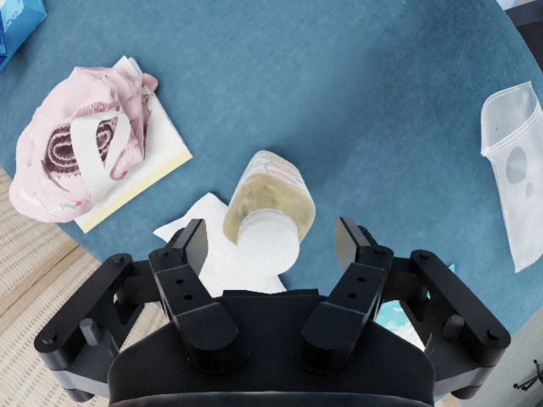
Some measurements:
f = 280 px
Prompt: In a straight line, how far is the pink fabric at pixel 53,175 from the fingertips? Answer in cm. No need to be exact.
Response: 23 centimeters

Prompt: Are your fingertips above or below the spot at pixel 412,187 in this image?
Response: below

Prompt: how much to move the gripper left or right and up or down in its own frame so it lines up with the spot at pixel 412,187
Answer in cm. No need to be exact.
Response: right: 18 centimeters, down: 2 centimeters

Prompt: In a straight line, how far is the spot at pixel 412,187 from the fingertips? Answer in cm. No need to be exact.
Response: 25 centimeters

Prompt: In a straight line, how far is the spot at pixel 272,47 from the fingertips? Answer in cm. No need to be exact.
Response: 23 centimeters

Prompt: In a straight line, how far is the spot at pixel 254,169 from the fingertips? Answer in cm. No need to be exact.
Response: 7 centimeters

